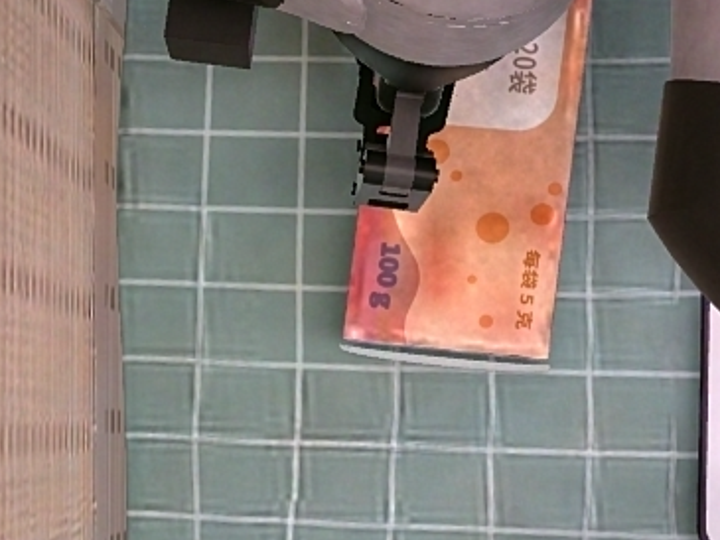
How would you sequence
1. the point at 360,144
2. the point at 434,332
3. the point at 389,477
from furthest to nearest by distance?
the point at 389,477 > the point at 434,332 > the point at 360,144

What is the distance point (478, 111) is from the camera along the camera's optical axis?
0.598 meters

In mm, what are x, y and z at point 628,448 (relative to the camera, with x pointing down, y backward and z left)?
(85, -625, -128)

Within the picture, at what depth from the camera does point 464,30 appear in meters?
0.341

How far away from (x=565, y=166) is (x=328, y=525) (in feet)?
0.673

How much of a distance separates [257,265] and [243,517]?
0.125 meters

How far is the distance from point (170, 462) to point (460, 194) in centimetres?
19.4

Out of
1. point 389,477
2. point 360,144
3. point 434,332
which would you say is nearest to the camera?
point 360,144

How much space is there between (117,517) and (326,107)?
10.02 inches

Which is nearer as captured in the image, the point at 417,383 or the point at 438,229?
the point at 438,229

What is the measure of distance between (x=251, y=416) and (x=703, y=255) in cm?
39.2

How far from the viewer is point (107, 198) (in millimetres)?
701

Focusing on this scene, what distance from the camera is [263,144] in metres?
0.649

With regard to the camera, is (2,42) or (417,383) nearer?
(2,42)

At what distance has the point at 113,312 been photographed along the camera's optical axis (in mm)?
708

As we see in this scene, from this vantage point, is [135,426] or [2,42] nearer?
[2,42]

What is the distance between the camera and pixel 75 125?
637mm

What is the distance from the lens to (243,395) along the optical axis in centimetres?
63.4

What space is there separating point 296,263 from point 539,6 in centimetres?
32.3

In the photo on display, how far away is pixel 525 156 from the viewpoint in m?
0.595

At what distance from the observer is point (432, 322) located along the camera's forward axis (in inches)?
23.13

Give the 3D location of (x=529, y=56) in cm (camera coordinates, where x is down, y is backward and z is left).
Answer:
(-9.9, -60.1, -7.8)

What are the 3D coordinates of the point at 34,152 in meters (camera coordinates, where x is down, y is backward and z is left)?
(-0.052, -0.564, 0.144)
